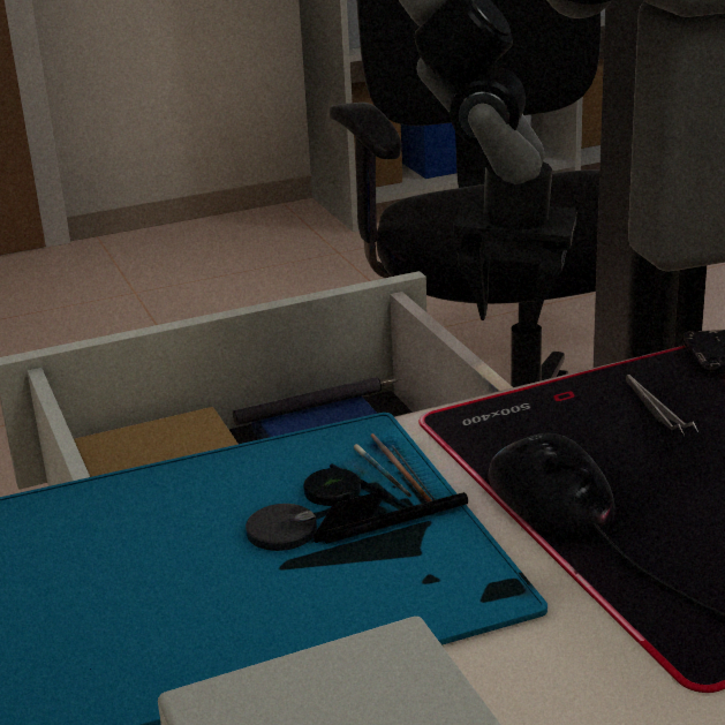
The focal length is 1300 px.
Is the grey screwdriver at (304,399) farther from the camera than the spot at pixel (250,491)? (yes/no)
yes
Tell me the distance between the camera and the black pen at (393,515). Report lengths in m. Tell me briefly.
About 0.956 m.
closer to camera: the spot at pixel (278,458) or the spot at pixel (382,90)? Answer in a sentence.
The closer one is the spot at pixel (278,458).
